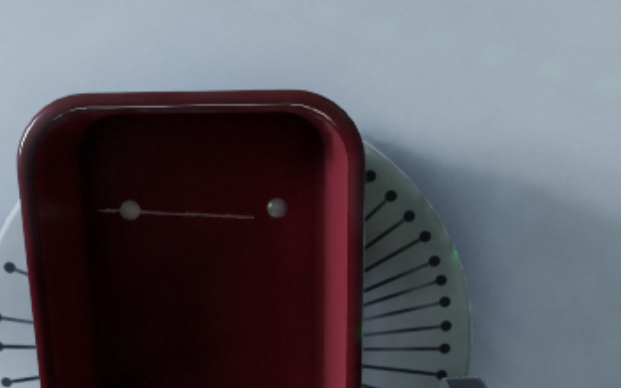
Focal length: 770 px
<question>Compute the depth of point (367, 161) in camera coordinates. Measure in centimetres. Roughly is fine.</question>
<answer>15 cm</answer>
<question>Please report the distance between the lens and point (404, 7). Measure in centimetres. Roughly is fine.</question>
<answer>18 cm</answer>
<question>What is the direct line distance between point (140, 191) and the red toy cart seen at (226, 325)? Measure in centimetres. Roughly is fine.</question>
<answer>3 cm</answer>
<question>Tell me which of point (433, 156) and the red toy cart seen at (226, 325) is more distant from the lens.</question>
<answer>Point (433, 156)</answer>
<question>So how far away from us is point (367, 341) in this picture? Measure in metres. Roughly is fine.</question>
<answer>0.16 m</answer>
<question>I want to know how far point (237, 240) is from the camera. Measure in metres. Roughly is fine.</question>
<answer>0.13 m</answer>
